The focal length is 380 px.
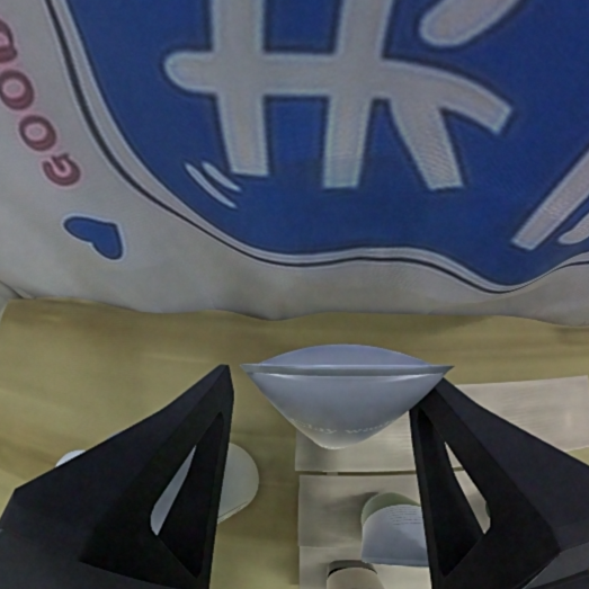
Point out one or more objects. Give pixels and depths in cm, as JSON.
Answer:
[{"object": "grey-blue cleanser tube", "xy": [338, 409], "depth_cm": 8.2}]

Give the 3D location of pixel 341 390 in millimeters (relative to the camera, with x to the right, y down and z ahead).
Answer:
(10, 21, 80)

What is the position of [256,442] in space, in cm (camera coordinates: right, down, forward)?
(-3.5, 12.8, 31.0)

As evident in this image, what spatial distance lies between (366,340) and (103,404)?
26.5 cm

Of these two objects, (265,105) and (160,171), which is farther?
(160,171)

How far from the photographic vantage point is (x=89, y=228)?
0.764 feet

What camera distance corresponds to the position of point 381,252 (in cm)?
22.7

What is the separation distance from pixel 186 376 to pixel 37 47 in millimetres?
288

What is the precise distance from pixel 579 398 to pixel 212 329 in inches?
12.30

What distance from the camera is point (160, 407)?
0.327 meters

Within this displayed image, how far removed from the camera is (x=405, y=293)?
0.275 meters

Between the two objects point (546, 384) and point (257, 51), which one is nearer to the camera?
point (257, 51)

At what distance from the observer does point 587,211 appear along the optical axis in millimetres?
127

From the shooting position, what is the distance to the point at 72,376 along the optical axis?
34.3 cm

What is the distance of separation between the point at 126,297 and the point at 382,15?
1.042 ft

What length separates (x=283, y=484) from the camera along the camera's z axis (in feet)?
0.961

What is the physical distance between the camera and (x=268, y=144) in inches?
5.52

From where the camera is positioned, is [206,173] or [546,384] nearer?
[206,173]
